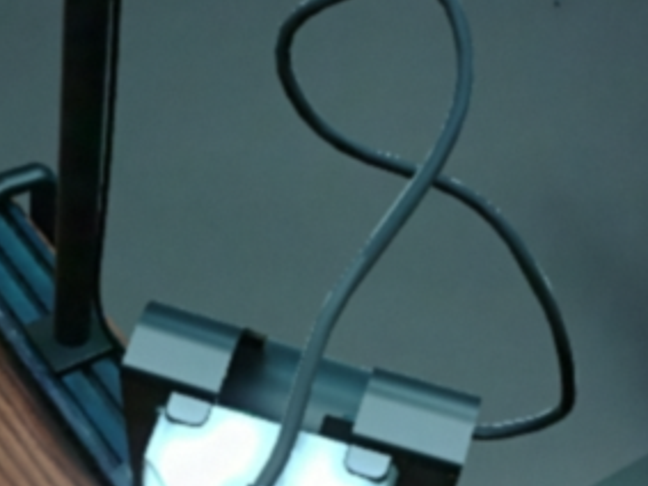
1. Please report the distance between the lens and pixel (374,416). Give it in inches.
roughly 16.1 inches
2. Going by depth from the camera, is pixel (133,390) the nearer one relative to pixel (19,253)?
yes
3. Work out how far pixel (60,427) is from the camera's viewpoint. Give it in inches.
roughly 37.5 inches
